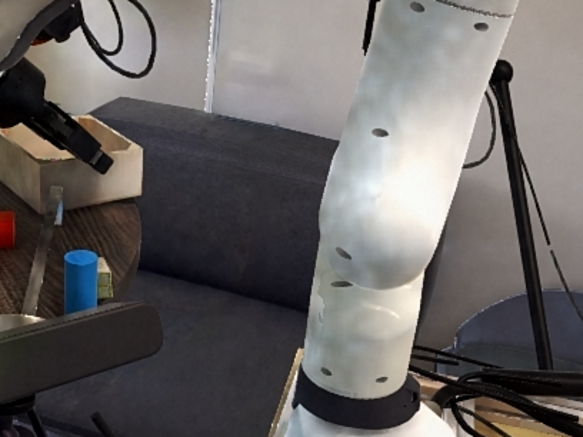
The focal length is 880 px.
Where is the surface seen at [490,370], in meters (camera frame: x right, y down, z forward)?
(0.260, 0.198, 1.135)

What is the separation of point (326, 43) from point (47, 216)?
1362 mm

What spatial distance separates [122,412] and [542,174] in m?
1.14

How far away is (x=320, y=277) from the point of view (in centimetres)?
87.5

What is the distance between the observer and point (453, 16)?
709mm

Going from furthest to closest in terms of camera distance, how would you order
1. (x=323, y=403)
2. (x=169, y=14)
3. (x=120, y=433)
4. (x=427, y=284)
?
(x=169, y=14)
(x=427, y=284)
(x=120, y=433)
(x=323, y=403)

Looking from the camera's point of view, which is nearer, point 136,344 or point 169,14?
point 136,344

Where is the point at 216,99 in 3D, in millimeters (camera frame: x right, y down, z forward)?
(-195, -311, 2304)

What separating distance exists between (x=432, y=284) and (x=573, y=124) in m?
0.51

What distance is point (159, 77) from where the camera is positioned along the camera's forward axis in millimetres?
2334

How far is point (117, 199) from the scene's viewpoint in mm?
1055

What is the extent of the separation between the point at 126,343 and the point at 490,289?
6.321 feet

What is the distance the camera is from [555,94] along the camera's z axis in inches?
80.96

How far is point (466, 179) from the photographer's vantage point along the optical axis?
219.3 cm

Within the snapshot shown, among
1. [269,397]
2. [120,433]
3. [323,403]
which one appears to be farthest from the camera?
[269,397]

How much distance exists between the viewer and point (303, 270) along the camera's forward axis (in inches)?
82.90

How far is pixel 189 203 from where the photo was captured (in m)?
2.14

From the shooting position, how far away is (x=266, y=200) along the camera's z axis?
6.857 feet

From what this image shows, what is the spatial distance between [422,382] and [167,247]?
114.3 centimetres

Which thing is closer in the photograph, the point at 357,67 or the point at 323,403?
the point at 323,403

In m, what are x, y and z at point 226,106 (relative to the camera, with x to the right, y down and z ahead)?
(-0.169, -0.292, 2.304)

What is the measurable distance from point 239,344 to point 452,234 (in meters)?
0.65

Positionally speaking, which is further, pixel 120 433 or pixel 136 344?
pixel 120 433
